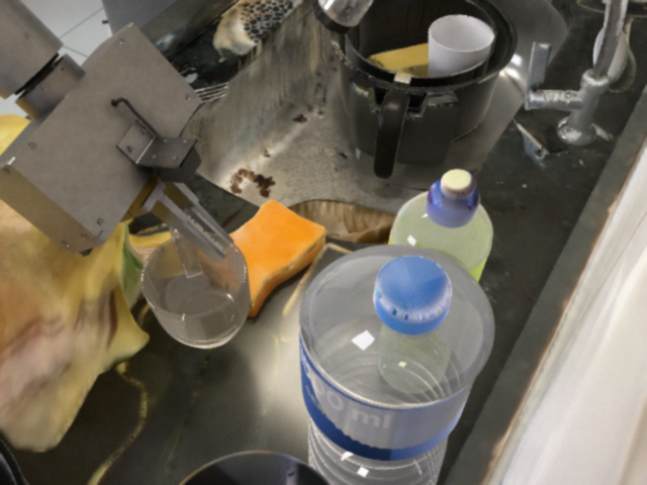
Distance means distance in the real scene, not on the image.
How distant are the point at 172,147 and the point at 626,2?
0.449m

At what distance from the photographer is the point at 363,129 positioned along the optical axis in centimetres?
87.0

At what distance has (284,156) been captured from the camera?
36.38 inches

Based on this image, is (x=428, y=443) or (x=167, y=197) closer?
(x=428, y=443)

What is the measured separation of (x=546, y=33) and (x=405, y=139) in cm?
28.8

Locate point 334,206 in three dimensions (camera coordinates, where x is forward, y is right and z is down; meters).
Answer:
(0.859, 0.014, -0.048)

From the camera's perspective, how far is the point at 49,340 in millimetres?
461

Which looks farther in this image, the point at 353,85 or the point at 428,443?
the point at 353,85

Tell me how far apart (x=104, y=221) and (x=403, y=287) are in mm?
242

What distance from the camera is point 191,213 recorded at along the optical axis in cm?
48.6

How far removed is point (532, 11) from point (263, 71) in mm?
410

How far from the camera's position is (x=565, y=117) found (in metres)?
0.735

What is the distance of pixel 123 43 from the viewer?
1.456ft

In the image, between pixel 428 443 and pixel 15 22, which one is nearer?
pixel 428 443

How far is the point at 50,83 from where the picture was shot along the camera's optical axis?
399 millimetres

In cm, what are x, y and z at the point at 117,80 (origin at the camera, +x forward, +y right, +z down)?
(43.5, -13.8, -10.9)

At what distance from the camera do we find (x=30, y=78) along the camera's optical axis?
1.283 feet
